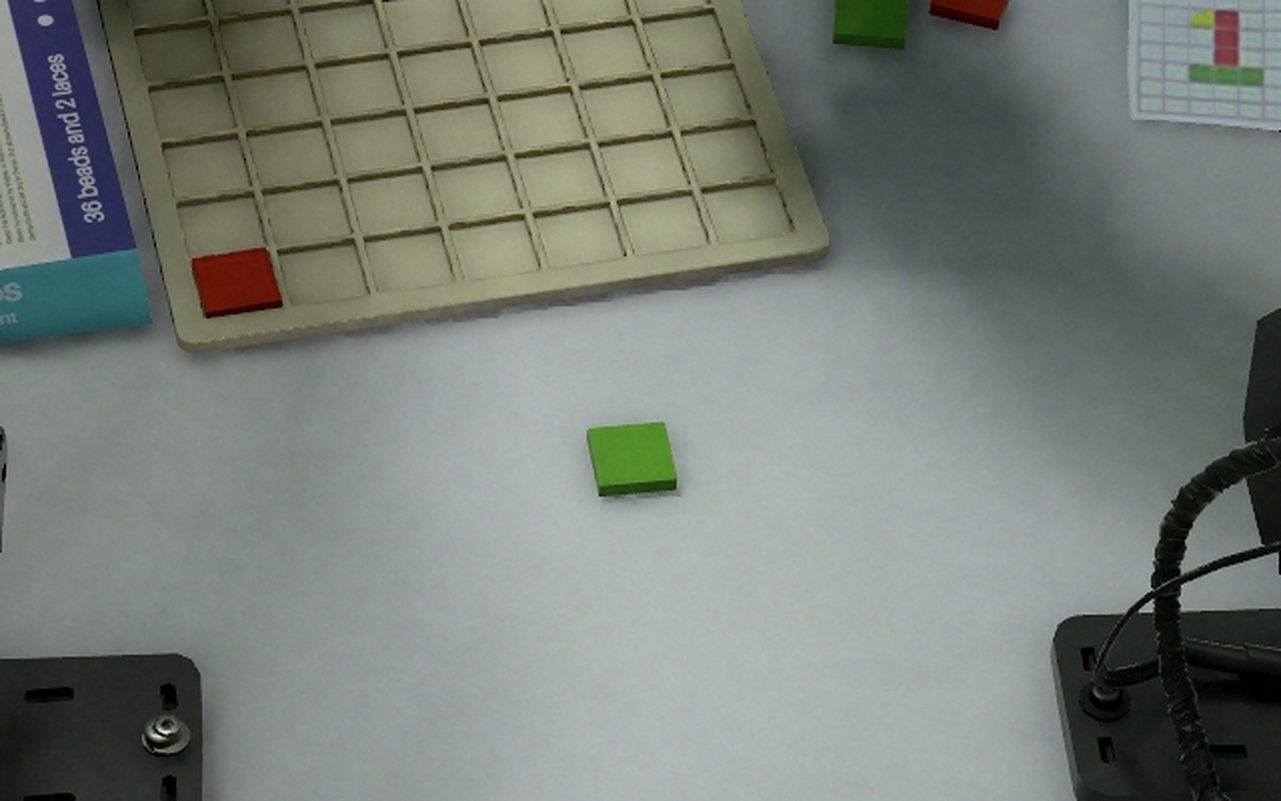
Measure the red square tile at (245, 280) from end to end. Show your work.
Actual span ≈ 2.6 cm
Endpoints: (196, 289), (276, 276)
Apparent span = √((276 - 196)² + (289 - 276)²) = 81 px
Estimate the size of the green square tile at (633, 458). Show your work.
Actual span ≈ 2.5 cm
Endpoints: (592, 462), (672, 455)
Apparent span = √((672 - 592)² + (462 - 455)²) = 80 px
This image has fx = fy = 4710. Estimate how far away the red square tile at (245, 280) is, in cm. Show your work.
Distance from the camera = focal length · actual span / apparent span = 4710 · 2.6 / 81 = 151.2 cm
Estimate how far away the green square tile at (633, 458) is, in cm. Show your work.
Distance from the camera = focal length · actual span / apparent span = 4710 · 2.5 / 80 = 147.2 cm
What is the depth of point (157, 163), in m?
1.573
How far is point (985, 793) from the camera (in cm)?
141.4
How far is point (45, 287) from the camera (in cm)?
151.1
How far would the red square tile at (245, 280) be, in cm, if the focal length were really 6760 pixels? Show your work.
Distance from the camera = focal length · actual span / apparent span = 6760 · 2.6 / 81 = 217.0 cm
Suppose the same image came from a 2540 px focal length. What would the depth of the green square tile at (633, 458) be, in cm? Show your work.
Distance from the camera = focal length · actual span / apparent span = 2540 · 2.5 / 80 = 79.4 cm
